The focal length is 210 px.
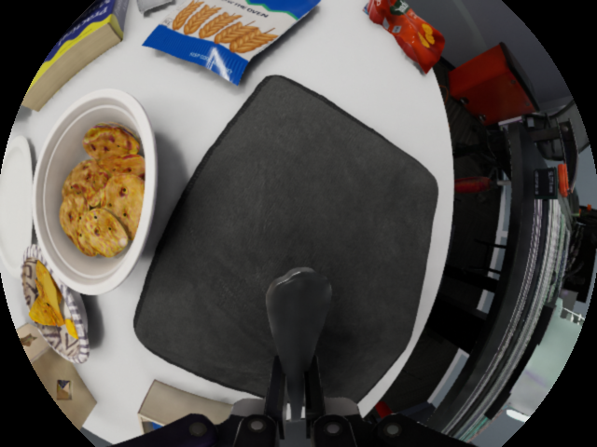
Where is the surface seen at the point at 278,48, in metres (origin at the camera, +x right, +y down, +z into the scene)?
(-0.021, -0.181, 0.162)

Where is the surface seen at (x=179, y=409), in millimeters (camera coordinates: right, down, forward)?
(-131, 205, 136)

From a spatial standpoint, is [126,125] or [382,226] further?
[382,226]

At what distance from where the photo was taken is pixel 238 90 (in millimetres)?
159

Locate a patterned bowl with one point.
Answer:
(77,301)

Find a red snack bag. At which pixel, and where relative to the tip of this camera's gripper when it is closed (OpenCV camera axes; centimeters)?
(411,41), offset (14.4, -30.3, 7.6)

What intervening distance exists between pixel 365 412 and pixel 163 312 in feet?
1.059

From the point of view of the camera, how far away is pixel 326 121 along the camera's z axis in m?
0.174

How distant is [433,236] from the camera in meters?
0.211

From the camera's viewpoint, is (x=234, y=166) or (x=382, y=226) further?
(x=382, y=226)

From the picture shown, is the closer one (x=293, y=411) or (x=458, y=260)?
(x=293, y=411)

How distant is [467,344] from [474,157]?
160.9cm

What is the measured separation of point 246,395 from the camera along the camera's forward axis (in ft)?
0.596

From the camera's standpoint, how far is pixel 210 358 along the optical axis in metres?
0.169

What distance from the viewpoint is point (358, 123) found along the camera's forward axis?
17.7 centimetres

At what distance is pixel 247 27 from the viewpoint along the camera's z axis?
130 millimetres

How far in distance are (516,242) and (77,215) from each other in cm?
40.9

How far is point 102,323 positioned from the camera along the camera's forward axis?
0.470ft

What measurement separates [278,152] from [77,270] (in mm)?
201
